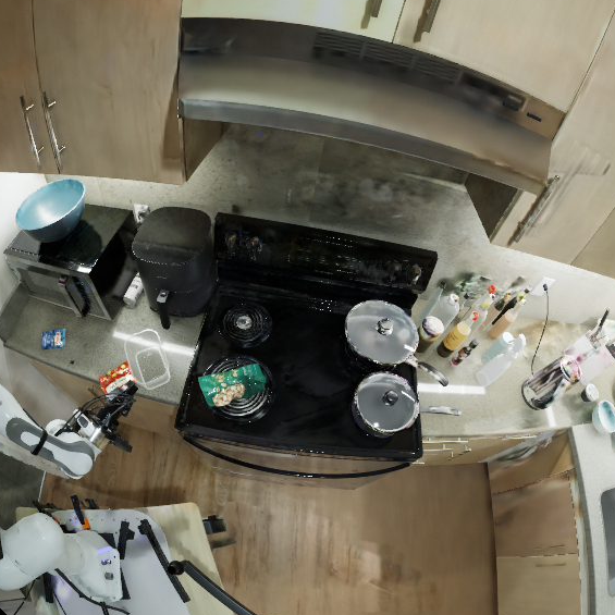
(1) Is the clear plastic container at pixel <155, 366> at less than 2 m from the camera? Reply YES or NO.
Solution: YES.
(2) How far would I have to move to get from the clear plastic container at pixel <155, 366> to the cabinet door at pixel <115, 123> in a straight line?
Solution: Best guess: 0.764 m.
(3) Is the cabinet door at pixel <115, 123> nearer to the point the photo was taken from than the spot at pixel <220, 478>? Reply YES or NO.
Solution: YES.
